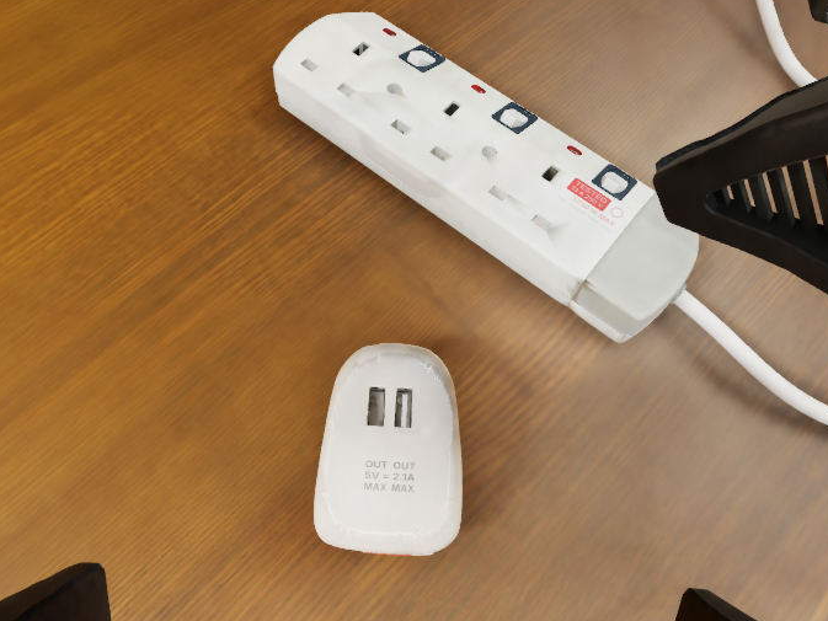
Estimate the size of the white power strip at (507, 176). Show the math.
Actual span ≈ 20.8 cm
Edge pixels: (301, 31), (678, 297)
Apparent span = √((678 - 301)² + (297 - 31)²) = 461 px
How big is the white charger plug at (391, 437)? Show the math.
Actual span ≈ 6.9 cm
Edge pixels: (384, 554), (398, 343)
Apparent span = √((398 - 384)² + (554 - 343)²) = 211 px
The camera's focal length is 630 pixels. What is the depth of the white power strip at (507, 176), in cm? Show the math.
Depth = focal length · actual span / apparent span = 630 · 20.8 / 461 = 28.4 cm
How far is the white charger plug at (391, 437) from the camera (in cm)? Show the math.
Depth = focal length · actual span / apparent span = 630 · 6.9 / 211 = 20.6 cm
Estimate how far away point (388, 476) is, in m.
0.20
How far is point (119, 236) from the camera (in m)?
0.28
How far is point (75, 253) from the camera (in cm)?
27.9
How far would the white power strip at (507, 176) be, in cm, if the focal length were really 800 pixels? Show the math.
Depth = focal length · actual span / apparent span = 800 · 20.8 / 461 = 36.1 cm
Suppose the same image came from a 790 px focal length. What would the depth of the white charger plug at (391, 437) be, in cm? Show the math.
Depth = focal length · actual span / apparent span = 790 · 6.9 / 211 = 25.8 cm
